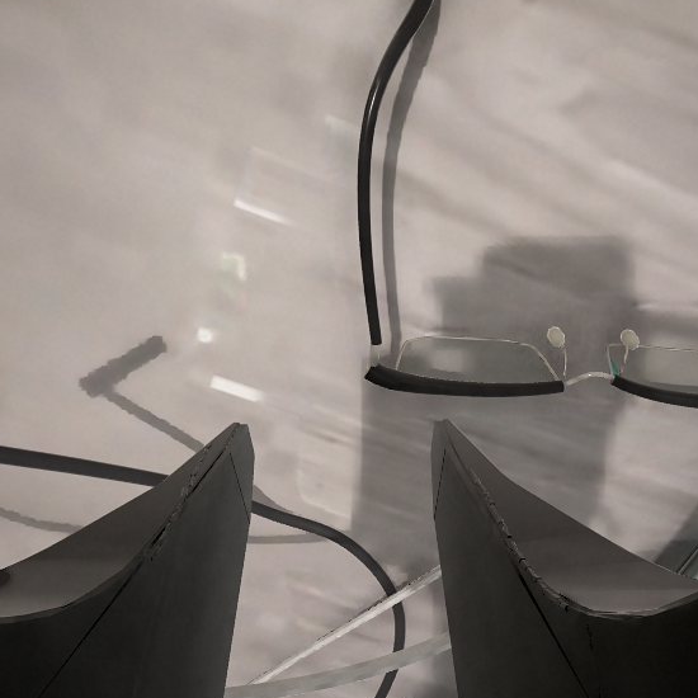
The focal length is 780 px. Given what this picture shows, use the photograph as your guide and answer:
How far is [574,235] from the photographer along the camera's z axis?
0.247 metres

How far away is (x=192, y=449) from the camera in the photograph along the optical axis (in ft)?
0.973

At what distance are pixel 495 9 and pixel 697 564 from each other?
22.3cm

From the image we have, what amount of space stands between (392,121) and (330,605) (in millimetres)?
206

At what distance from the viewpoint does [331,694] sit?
0.362m

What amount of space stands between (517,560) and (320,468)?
0.221m

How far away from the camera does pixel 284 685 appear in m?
0.172

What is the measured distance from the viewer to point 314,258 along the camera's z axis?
0.256 m

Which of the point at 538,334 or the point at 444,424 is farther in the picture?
the point at 538,334

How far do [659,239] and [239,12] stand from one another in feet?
0.477

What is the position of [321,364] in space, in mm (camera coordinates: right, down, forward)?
(-10, 6, 276)

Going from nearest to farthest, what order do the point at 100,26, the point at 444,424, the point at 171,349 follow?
the point at 444,424 < the point at 100,26 < the point at 171,349

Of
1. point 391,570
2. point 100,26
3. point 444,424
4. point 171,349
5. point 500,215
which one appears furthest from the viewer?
point 391,570

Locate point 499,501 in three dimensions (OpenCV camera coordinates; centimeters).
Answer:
(1.9, 1.9, 9.9)

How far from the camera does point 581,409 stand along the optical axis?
0.916ft

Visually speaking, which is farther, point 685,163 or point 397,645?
point 397,645

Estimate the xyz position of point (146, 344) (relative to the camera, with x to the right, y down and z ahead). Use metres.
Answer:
(-0.071, -0.002, 0.275)

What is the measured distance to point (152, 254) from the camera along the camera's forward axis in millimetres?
258

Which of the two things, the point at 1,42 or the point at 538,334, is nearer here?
the point at 1,42

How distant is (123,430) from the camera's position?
294mm

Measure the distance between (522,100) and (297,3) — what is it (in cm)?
7.0

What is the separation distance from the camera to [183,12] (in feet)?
0.726

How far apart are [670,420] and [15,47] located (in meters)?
0.247
